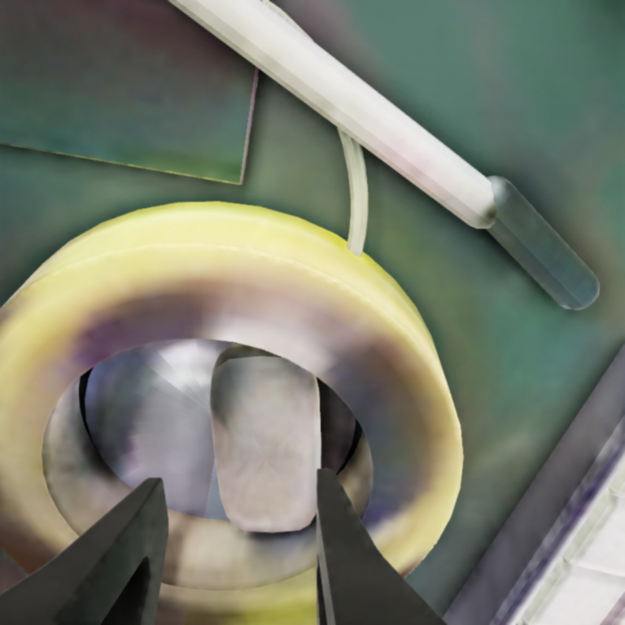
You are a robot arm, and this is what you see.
Q: Looking at the image, how far left or right of the fingertips is the point at (584, 78)?
A: 6.1 cm to the right
Q: Looking at the image, how far left or right of the fingertips is the point at (622, 399)?
A: 7.8 cm to the right
Q: Looking at the image, how far left or right of the fingertips is the point at (464, 164)?
A: 4.0 cm to the right
Q: Can you tell how far the point at (622, 399) is from the camera?
A: 12.8 cm
Q: the depth at the point at (584, 78)?
A: 10.8 cm
